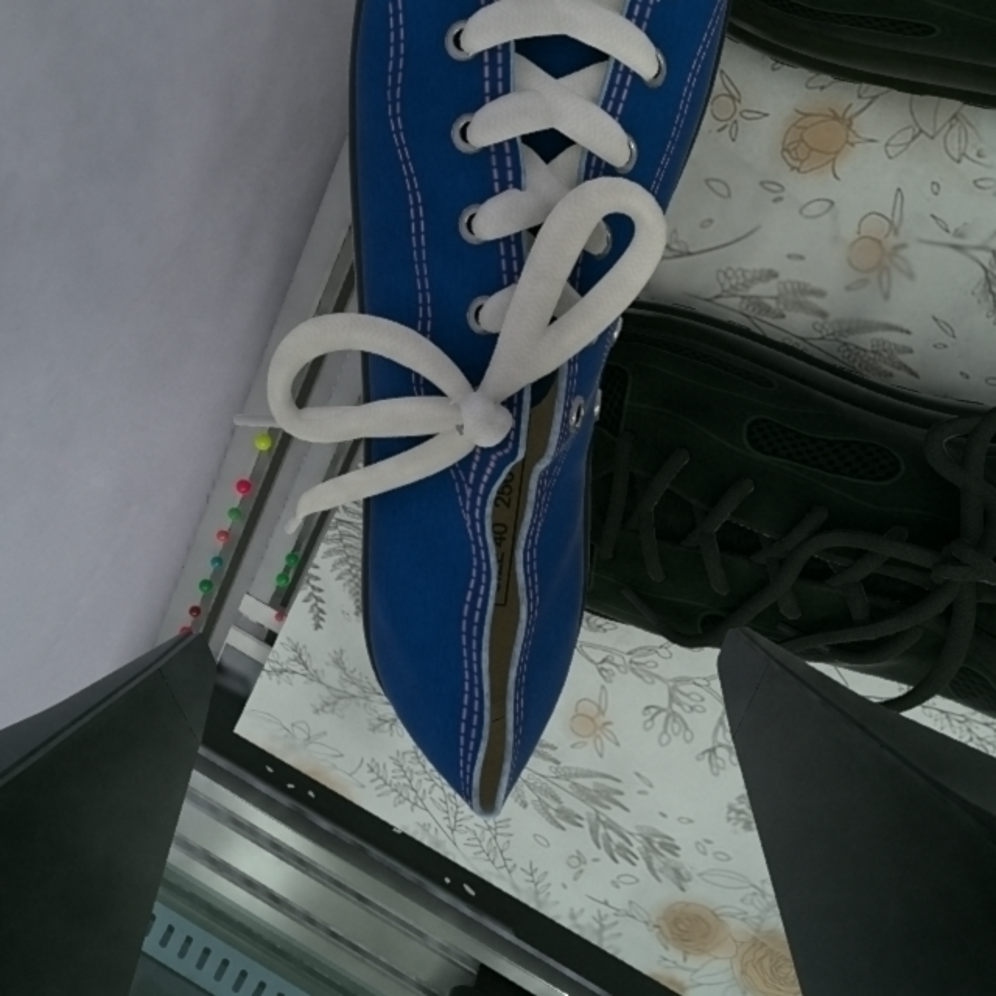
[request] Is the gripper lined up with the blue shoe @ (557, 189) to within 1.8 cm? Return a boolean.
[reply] False
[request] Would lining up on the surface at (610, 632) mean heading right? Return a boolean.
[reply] True
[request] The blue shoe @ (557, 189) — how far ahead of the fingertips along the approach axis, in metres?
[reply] 0.085 m
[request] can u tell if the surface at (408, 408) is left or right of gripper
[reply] Left
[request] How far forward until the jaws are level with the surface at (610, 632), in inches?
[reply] 4.1 in
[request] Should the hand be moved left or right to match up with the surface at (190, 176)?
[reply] Left
